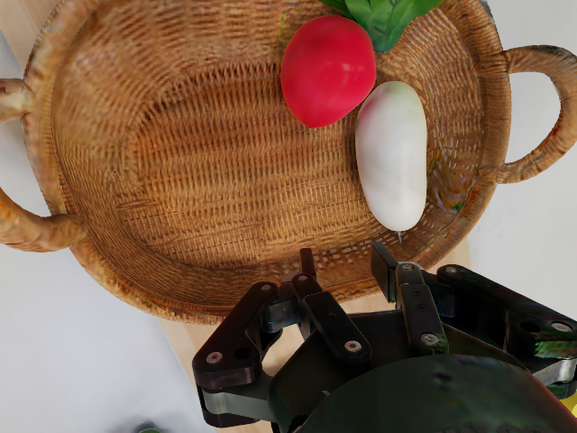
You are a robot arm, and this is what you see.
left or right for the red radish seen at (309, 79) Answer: left
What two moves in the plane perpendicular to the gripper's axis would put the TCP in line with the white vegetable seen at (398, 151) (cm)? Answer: right: 5.6 cm, then up: 6.1 cm
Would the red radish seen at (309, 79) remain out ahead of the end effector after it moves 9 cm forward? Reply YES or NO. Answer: NO
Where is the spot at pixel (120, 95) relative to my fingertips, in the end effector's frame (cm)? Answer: left: 16.2 cm, then up: 10.4 cm, then forward: 7.4 cm
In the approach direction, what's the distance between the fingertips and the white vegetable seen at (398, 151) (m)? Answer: 0.073 m
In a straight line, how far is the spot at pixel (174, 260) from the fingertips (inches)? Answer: 6.6 in
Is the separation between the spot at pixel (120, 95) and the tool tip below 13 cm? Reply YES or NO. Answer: NO
